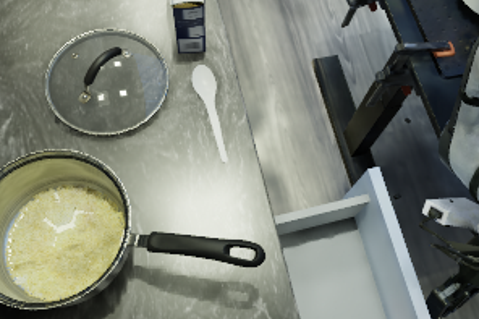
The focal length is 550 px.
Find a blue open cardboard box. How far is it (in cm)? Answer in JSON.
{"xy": [186, 12], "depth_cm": 72.7}
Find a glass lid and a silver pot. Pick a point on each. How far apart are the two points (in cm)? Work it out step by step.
Glass lid: pixel (135, 80), depth ≈ 77.6 cm
Silver pot: pixel (26, 172), depth ≈ 65.7 cm
Gap in the image plane ≈ 14.8 cm
Depth gap = 77.6 - 65.7 = 11.9 cm
Total distance = sqrt(gap in the image plane^2 + depth gap^2) = sqrt(14.8^2 + 11.9^2) = 19.0 cm
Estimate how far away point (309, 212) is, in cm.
83.5
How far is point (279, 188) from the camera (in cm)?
166.8
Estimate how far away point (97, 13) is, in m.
0.838
